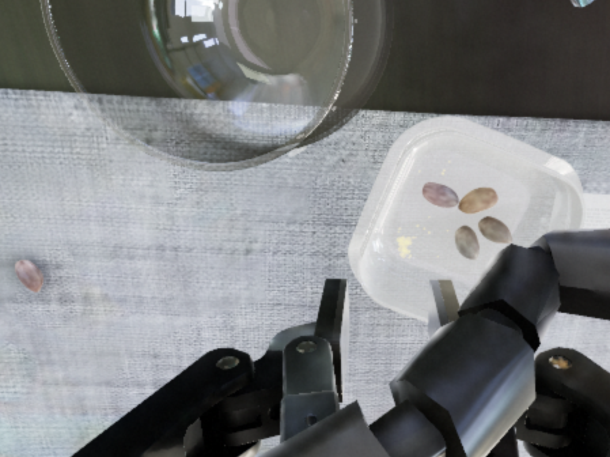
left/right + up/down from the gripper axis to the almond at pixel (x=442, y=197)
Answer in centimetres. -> right by 2.6 cm, up by 1.6 cm
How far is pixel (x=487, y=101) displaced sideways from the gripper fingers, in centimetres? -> right by 4.5 cm
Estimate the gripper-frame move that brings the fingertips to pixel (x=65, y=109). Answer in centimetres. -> left by 14.3 cm, up by 5.4 cm, forward by 7.8 cm
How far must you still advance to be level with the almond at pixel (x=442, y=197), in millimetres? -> 69 mm
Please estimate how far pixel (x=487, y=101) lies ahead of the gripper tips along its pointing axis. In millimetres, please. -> 80 mm
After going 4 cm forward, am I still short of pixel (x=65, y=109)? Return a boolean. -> true
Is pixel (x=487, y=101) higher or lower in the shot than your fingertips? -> higher
